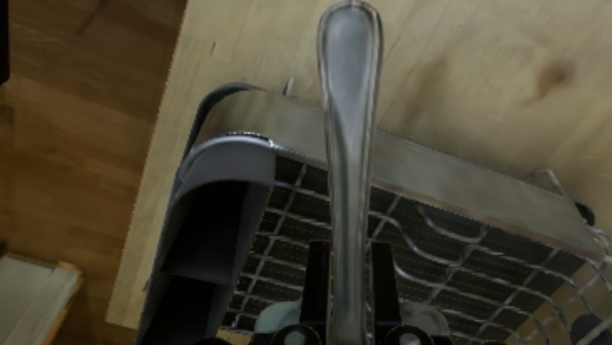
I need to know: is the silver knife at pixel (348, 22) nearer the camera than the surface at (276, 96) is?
Yes
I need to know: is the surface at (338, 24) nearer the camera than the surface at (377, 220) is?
Yes
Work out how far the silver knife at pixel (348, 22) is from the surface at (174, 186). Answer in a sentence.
The surface at (174, 186) lies at a distance from the silver knife at pixel (348, 22) of about 7.4 inches.
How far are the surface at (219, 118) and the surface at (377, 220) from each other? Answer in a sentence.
The straight-line distance between the surface at (219, 118) and the surface at (377, 220) is 7.6 inches.
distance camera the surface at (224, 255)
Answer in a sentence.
Looking through the camera, the surface at (224, 255) is about 13.6 inches away.
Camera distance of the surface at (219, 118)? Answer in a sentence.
In this image, the depth of the surface at (219, 118) is roughly 12.2 inches.
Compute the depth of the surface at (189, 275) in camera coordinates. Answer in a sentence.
The photo places the surface at (189, 275) at a depth of 12.7 inches.
